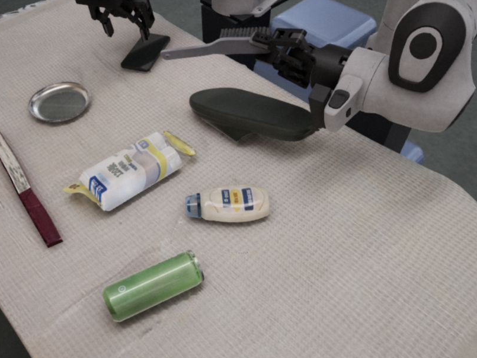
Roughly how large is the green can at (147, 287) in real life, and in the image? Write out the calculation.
True size ≈ 14.6 cm
Opposite edges: (107, 306), (199, 264)
Size in pixels = √((199 − 107)² + (306 − 264)²) = 101 px
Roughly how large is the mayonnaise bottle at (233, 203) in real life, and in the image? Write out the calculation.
True size ≈ 11.7 cm
Opposite edges: (200, 203), (269, 203)
Size in pixels = 269 − 200 = 69 px
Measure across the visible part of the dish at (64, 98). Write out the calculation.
True size ≈ 13.8 cm
Opposite edges: (28, 109), (90, 94)
Size in pixels = √((90 − 28)² + (109 − 94)²) = 64 px
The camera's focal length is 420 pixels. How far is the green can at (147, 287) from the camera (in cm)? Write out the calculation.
Depth = focal length × true size / size in pixels = 420 × 14.6 / 101 = 60.7 cm
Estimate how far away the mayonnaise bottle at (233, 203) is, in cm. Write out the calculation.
Depth = focal length × true size / size in pixels = 420 × 11.7 / 69 = 71.2 cm
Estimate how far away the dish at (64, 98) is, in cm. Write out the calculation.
Depth = focal length × true size / size in pixels = 420 × 13.8 / 64 = 90.6 cm
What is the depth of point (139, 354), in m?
0.607
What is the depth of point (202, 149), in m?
0.851
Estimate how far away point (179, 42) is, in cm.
108.2
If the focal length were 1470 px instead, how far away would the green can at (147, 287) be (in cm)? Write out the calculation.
Depth = focal length × true size / size in pixels = 1470 × 14.6 / 101 = 212.5 cm
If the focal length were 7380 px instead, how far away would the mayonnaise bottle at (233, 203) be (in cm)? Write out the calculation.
Depth = focal length × true size / size in pixels = 7380 × 11.7 / 69 = 1251.4 cm
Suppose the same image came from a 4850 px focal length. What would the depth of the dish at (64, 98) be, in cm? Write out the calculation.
Depth = focal length × true size / size in pixels = 4850 × 13.8 / 64 = 1045.8 cm
